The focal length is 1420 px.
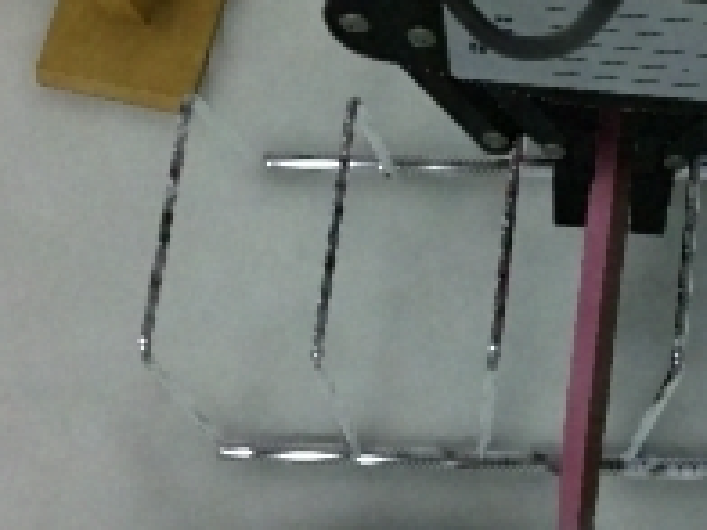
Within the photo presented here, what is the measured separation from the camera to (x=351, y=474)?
37.8cm

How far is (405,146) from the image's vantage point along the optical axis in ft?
1.310

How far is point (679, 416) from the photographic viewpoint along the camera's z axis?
0.368 m

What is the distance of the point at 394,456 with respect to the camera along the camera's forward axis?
1.219ft

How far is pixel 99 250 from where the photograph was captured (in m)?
0.406

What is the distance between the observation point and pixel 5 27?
429 mm

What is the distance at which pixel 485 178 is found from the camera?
0.393 metres

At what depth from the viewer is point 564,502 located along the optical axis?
0.870 ft

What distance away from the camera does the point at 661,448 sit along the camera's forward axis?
0.367 meters
